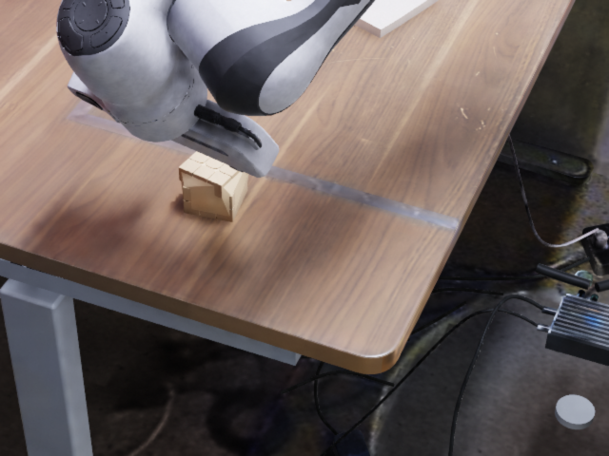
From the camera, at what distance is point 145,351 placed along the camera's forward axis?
252.7 centimetres

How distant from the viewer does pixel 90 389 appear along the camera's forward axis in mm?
2457

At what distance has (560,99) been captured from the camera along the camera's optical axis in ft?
9.367

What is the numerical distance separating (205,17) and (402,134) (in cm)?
49.2

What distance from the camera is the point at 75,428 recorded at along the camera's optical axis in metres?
1.597

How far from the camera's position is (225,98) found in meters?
1.160

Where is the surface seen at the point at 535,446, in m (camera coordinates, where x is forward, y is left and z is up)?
(2.379, -0.391, -0.371)

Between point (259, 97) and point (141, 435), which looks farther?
point (141, 435)

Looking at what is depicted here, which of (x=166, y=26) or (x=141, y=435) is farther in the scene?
(x=141, y=435)

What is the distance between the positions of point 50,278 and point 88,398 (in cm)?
101.6

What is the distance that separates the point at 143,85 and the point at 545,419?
1.426 meters

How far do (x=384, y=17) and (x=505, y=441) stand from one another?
919 mm

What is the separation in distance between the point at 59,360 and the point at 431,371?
111.1 centimetres

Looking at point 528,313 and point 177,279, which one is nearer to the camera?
point 177,279

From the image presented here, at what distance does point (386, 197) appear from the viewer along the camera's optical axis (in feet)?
4.989

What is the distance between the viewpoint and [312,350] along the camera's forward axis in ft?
4.483

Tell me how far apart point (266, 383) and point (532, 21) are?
945 millimetres

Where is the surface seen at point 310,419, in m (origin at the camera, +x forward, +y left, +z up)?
(2.415, -0.011, -0.329)

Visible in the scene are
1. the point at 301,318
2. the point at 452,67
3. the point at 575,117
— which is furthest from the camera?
the point at 575,117

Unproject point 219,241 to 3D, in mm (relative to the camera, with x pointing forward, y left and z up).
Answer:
(1462, 89, -14)

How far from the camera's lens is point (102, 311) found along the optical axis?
2.600 metres

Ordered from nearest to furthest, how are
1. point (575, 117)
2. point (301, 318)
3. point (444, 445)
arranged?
point (301, 318), point (444, 445), point (575, 117)

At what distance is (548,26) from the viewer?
1.775 m
